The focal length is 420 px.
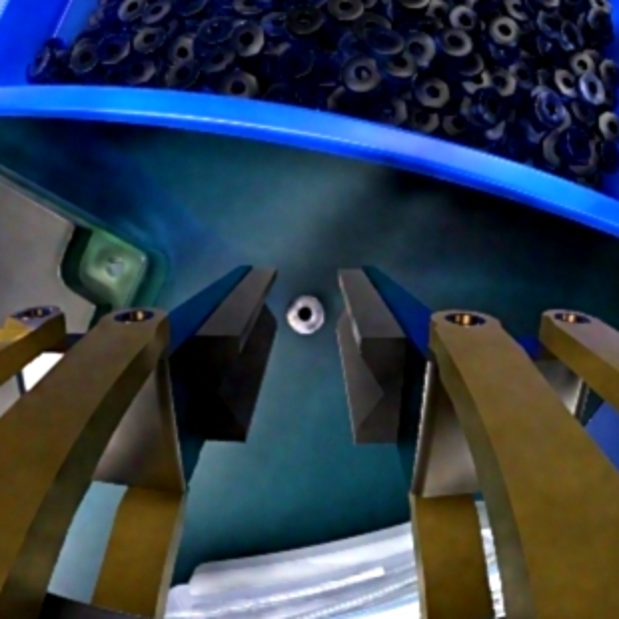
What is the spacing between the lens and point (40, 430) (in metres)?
0.03

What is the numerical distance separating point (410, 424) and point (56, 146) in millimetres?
188

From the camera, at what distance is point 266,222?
0.531ft

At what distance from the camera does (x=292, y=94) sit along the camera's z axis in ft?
0.47

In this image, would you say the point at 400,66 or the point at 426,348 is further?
the point at 400,66

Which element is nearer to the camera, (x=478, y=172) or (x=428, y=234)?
(x=478, y=172)

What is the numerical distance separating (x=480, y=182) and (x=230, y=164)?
9.6cm

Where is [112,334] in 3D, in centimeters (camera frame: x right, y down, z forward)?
(-2.4, 0.3, 4.9)

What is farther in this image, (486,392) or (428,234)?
(428,234)

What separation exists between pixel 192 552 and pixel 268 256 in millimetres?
138

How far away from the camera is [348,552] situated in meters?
0.15

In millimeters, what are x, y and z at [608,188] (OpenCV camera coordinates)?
(134, -53, 151)

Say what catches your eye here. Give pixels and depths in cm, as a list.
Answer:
- loose ring (312, 306): 15.8 cm

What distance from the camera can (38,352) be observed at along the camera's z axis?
5.0 cm

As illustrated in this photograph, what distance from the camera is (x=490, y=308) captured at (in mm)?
163

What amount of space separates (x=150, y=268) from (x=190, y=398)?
0.306 feet

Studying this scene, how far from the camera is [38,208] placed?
12.7 cm

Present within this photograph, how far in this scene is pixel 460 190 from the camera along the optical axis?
16.1 centimetres
